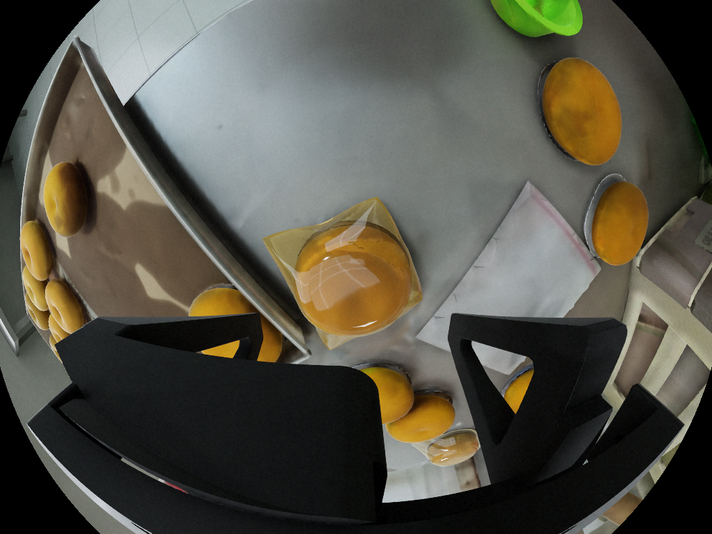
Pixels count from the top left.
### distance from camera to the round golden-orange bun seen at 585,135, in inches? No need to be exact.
4 inches

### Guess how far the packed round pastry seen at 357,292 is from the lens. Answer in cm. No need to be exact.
16 centimeters

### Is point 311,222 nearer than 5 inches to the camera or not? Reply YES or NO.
NO

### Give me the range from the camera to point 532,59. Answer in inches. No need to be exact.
4 inches

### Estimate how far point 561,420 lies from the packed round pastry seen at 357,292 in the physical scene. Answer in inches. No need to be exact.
5 inches

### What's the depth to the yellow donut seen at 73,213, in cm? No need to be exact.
13 centimeters

